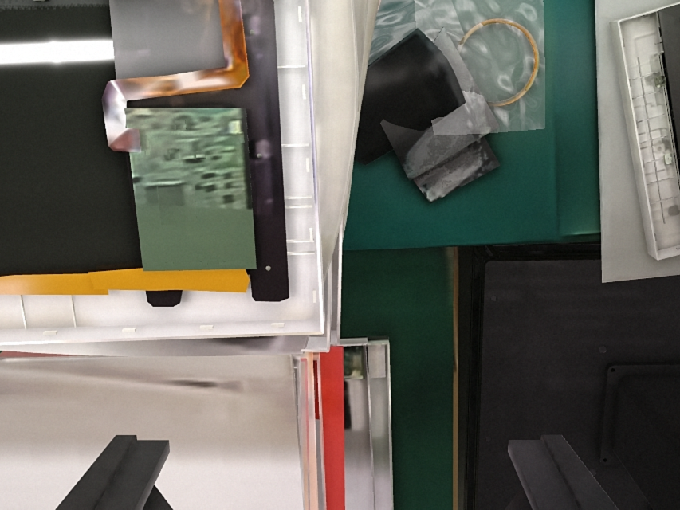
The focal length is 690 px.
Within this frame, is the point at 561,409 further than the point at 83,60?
Yes

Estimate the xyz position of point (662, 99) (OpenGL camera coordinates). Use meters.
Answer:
(0.330, 0.159, -0.701)

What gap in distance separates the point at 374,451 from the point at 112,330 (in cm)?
51.6

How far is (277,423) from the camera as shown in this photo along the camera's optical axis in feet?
2.08

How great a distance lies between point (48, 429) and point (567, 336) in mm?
766

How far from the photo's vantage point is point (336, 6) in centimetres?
39.7

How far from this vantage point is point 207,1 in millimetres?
386

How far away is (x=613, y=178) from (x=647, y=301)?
41.2cm

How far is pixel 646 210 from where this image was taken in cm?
71.9

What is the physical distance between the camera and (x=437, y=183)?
2.395 ft

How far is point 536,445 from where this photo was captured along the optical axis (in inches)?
5.97

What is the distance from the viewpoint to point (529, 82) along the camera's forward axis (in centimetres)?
69.8

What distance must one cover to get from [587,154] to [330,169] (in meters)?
0.41

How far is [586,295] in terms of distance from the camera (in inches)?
41.78

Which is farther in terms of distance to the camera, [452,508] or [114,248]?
[452,508]

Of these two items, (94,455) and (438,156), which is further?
(438,156)

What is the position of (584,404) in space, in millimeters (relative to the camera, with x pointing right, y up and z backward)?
(395, -241, -1108)
